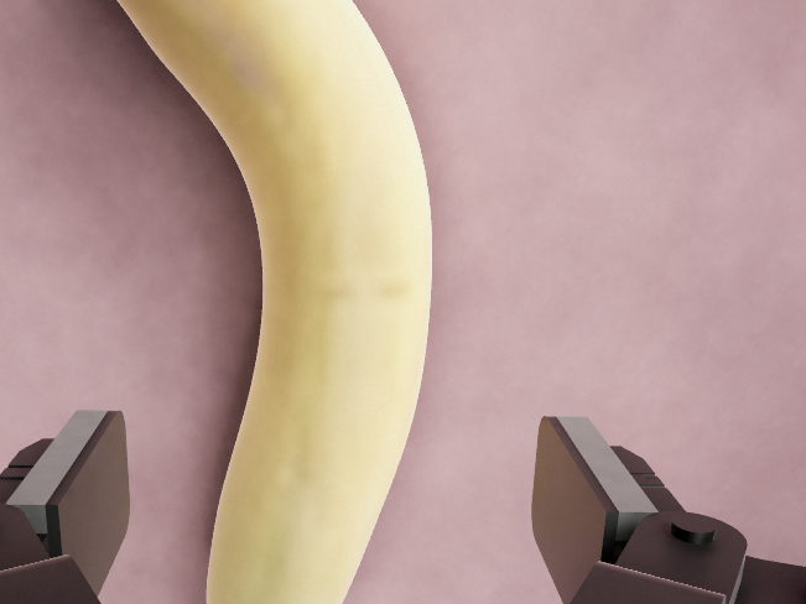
I need to line up with the yellow banana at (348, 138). How far sideways? Tell me briefly. Probably 0.3 cm to the right.
Up or down, going by the wrist camera, to point the end effector at the yellow banana? Tell me briefly. Up, toward the yellow banana.
Measure the sideways offset of the point at (650, 123) from the jaws. Answer in a sentence. It comes to 7.3 cm to the right.
The point at (441, 515) closer than 5 cm to the fingertips? Nope
need to line the fingers up with the point at (120, 264), which way, left or right? Tell me briefly. Looks like left.
